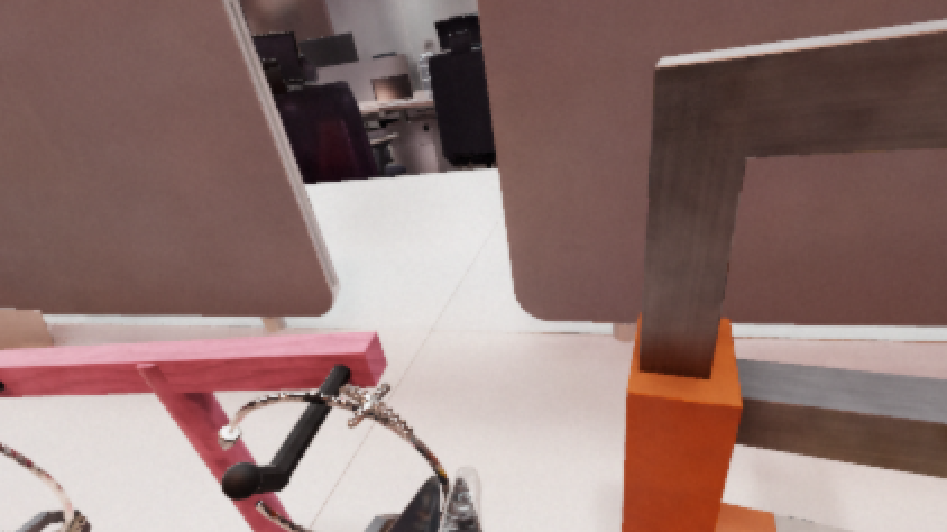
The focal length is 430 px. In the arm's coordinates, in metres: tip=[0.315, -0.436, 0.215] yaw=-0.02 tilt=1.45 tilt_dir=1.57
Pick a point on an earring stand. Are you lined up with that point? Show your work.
Earring stand: at (252, 367)
Going straight down, the gripper lands: below the picture
Gap right in the picture ≈ -0.053 m
Gap up in the picture ≈ 0.026 m
Picture right, in the arm's axes = (cos(yaw), sin(yaw)) = (cos(-0.02), sin(-0.02)) = (1.000, -0.020)
Picture up, in the arm's axes = (-sin(yaw), cos(yaw)) = (0.020, 1.000)
Move = gap right · picture right + gap up · picture up = -0.053 · (1.000, -0.020) + 0.026 · (0.020, 1.000) = (-0.052, 0.027) m
Goal = tip + move = (0.315, -0.436) + (-0.052, 0.027) = (0.263, -0.409) m
Length of the move = √((-0.052)² + 0.027²) = 0.059 m
Lined up (within 0.02 m)? 0.059 ≥ 0.02, so no
